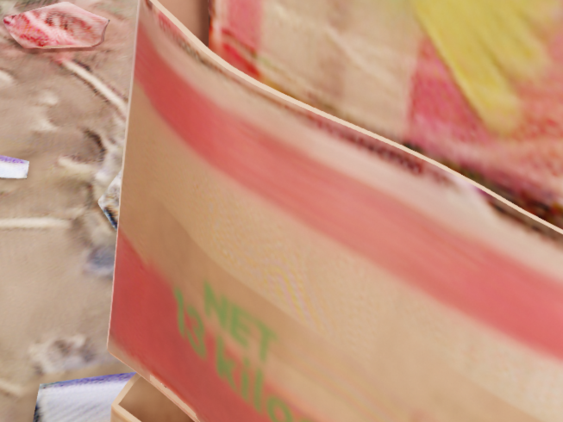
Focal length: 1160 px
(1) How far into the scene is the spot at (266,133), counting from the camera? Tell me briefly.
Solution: Its depth is about 577 millimeters.
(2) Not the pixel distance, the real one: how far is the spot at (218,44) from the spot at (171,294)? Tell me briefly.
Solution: ~156 millimeters
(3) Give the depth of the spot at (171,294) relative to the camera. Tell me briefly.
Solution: The spot at (171,294) sits about 715 millimeters away.
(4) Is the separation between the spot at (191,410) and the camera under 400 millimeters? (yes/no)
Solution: No
